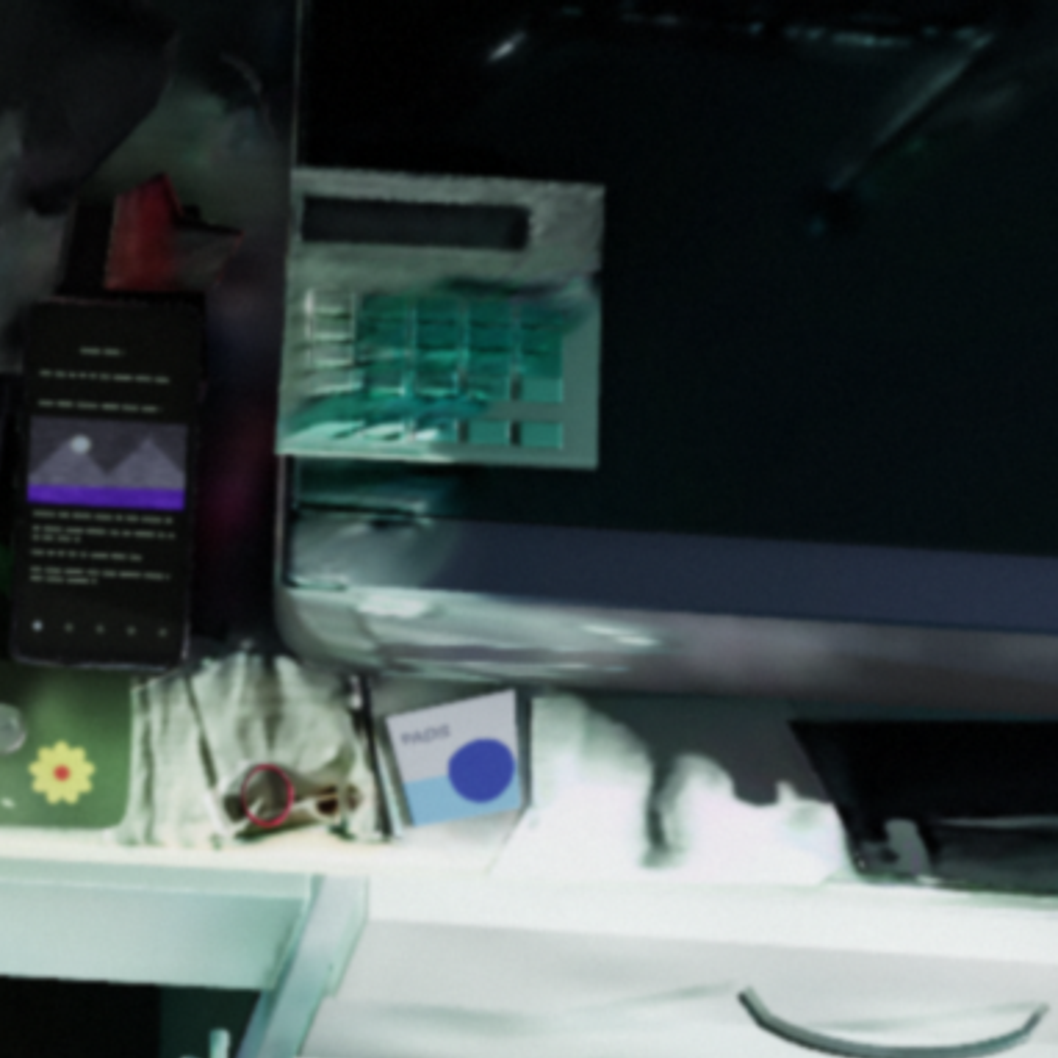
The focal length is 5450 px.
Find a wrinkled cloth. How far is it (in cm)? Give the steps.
Position in the image: (189, 721)
Endpoints: (127, 746), (368, 746)
Apparent size = 368 - 127 = 241 px
True size ≈ 10.6 cm
Depth = focal length · true size / apparent size = 5450 · 10.6 / 241 = 239.7 cm
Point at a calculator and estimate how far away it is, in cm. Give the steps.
Position in the image: (414, 267)
Endpoints: (282, 309), (600, 327)
Apparent size = √((600 - 282)² + (327 - 309)²) = 319 px
True size ≈ 13.3 cm
Depth = focal length · true size / apparent size = 5450 · 13.3 / 319 = 227.2 cm
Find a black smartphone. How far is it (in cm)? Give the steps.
Position in the image: (139, 499)
Endpoints: (96, 666), (114, 299)
Apparent size = √((114 - 96)² + (666 - 299)²) = 367 px
True size ≈ 16.3 cm
Depth = focal length · true size / apparent size = 5450 · 16.3 / 367 = 242.1 cm
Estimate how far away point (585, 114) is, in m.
2.320
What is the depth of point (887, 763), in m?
2.421
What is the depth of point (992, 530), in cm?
227.7
